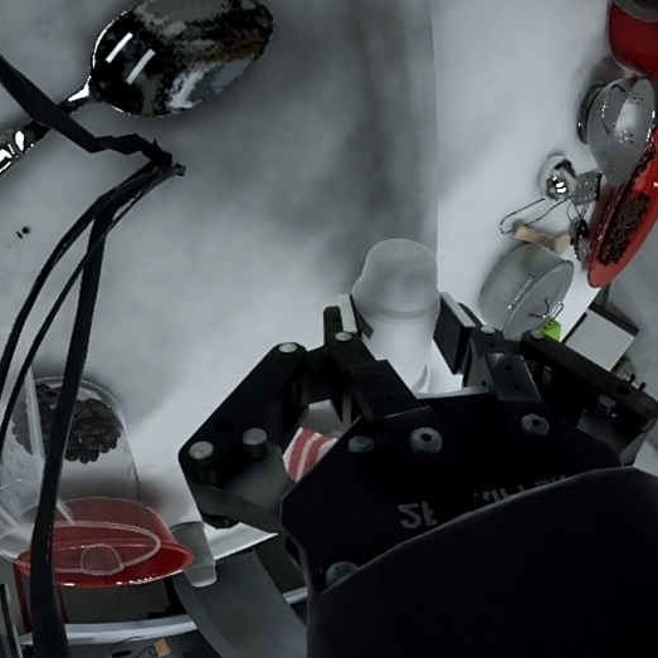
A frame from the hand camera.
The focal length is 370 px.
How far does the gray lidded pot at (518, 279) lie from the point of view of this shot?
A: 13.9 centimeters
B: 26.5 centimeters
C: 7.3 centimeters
B
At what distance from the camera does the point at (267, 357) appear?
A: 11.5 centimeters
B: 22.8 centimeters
A
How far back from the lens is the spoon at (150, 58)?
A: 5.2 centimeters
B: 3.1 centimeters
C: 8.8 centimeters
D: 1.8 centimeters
C
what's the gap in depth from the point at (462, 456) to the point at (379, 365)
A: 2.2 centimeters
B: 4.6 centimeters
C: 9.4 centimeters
A
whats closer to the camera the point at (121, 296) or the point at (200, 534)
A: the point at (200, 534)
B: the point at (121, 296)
B
